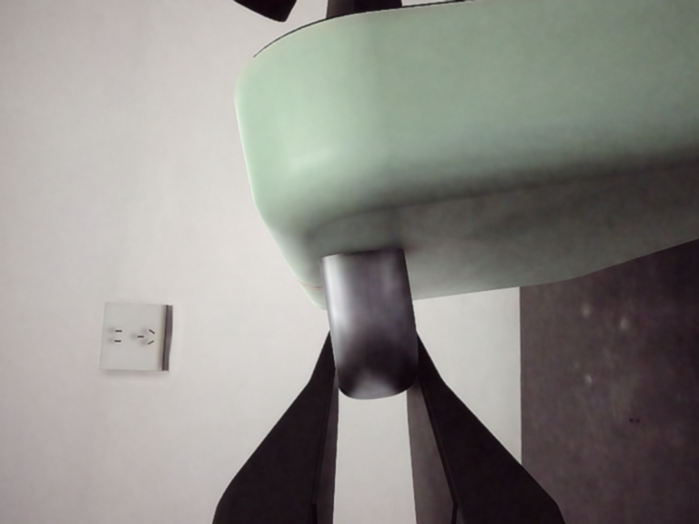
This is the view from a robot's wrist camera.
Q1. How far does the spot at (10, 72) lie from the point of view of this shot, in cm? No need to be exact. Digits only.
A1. 77

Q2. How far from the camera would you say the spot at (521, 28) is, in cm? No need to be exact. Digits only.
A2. 9

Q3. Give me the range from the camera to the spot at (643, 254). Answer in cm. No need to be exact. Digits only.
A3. 24

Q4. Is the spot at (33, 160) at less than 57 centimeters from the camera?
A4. no

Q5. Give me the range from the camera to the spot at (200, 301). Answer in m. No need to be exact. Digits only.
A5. 0.71

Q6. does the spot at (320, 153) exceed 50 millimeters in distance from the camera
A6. yes

